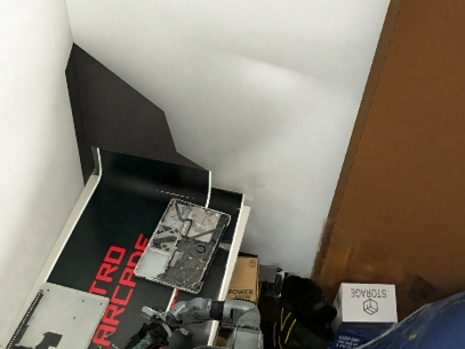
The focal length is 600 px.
The depth at the opened laptop chassis at 183,274 is one hundred ninety-nine centimetres.
A straight line from the opened laptop chassis at 183,274 to the silver laptop bottom cover at 72,322 would be thirty-six centimetres long.
The true width of the opened laptop chassis at 183,274 is twenty-three centimetres.
